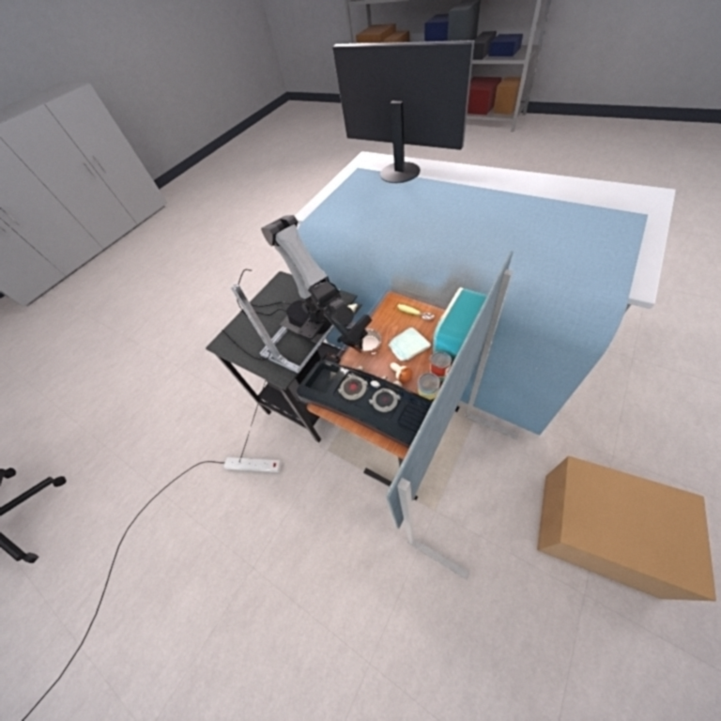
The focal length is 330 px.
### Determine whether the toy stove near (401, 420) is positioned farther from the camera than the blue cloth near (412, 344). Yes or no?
No

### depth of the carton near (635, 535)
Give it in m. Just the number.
1.10

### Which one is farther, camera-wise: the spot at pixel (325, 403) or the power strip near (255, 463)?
power strip near (255, 463)

